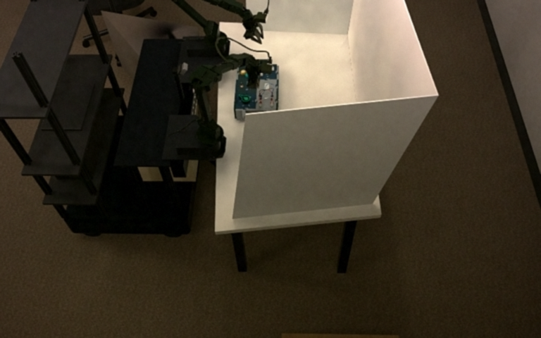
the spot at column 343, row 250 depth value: 276 centimetres
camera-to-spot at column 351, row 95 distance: 277 centimetres
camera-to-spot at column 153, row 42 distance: 289 centimetres
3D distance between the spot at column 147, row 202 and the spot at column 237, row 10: 112 centimetres
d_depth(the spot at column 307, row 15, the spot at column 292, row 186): 78 centimetres
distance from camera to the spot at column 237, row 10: 253 centimetres
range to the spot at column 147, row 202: 288 centimetres
